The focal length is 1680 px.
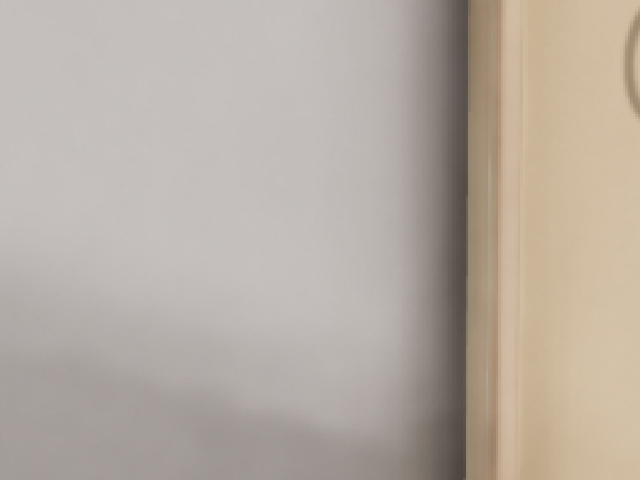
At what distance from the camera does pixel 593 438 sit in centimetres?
19.6

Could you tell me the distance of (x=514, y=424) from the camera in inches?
6.93

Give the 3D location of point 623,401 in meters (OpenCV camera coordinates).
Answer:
(0.036, 0.019, 0.197)

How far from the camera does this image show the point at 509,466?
0.176 metres

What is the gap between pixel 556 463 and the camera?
0.194 metres

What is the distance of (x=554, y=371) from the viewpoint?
19.3cm

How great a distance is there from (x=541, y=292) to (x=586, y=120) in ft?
0.067

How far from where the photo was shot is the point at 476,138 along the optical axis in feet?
0.593

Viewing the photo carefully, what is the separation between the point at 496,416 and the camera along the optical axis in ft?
0.576

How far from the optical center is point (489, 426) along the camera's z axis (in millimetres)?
177

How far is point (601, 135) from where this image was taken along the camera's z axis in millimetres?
192

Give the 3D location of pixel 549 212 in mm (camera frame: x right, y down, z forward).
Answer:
(26, -3, 190)

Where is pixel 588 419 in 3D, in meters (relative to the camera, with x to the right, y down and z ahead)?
(0.032, 0.021, 0.195)
